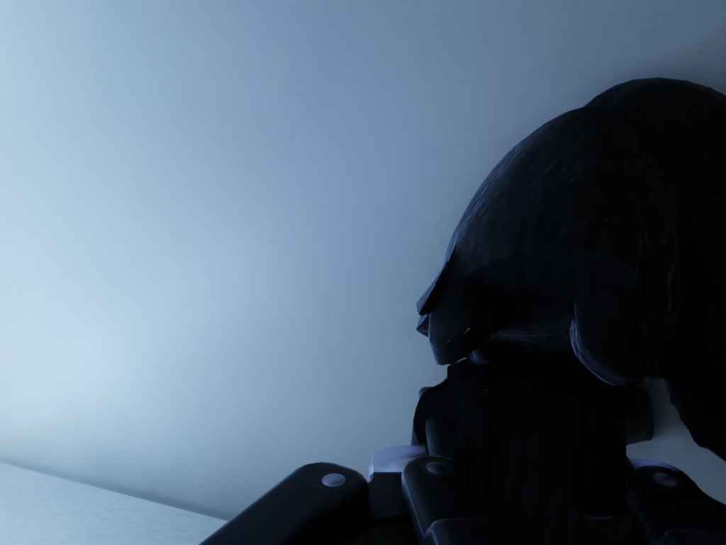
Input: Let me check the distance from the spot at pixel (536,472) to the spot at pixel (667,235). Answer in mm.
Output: 49 millimetres
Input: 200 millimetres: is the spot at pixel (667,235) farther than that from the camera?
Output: no
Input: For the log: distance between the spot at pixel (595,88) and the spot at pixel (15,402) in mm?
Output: 269 millimetres
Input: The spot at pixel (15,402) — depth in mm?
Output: 303 millimetres
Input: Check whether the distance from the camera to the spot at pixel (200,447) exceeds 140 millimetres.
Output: yes
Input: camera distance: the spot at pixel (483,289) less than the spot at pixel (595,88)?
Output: yes
